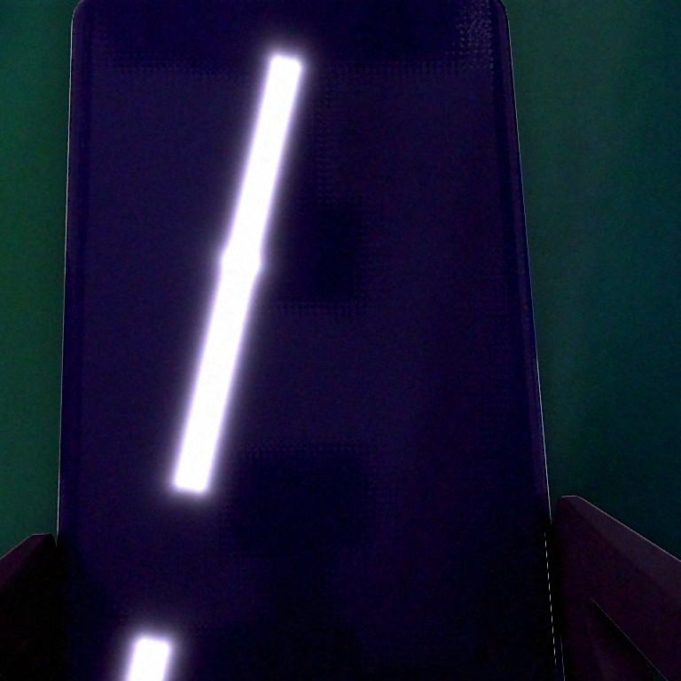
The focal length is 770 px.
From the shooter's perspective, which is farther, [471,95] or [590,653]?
[471,95]

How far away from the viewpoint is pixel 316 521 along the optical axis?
112 mm

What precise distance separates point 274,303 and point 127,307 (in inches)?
0.87

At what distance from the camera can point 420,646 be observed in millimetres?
109

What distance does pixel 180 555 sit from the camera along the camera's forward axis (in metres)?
0.110

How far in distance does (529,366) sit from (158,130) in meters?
0.069

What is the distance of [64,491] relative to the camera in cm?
11.1

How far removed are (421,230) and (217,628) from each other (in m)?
0.066

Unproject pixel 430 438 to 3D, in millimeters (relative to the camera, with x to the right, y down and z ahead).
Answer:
(13, 15, 115)

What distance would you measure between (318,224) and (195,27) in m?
0.039

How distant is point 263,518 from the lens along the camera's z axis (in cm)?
11.1

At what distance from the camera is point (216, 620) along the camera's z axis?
0.108 m

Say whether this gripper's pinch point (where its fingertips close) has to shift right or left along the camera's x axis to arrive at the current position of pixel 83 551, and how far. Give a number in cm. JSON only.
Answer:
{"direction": "left", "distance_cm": 3.2}

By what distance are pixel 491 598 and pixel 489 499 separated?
0.014 m

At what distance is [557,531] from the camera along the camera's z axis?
11.2 centimetres

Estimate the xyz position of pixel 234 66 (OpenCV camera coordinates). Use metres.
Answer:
(-0.017, -0.044, 0.124)

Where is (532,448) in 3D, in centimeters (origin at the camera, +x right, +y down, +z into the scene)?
(2.9, 1.6, 11.5)

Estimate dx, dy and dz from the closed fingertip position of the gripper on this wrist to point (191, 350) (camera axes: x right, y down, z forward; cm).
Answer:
(-1.7, -2.9, 0.1)

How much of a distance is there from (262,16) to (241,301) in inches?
1.89

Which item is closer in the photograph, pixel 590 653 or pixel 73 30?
pixel 590 653

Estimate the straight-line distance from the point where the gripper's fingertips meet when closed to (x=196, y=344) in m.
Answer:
0.035

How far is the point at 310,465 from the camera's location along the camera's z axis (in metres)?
0.113

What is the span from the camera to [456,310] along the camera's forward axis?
11.8 cm
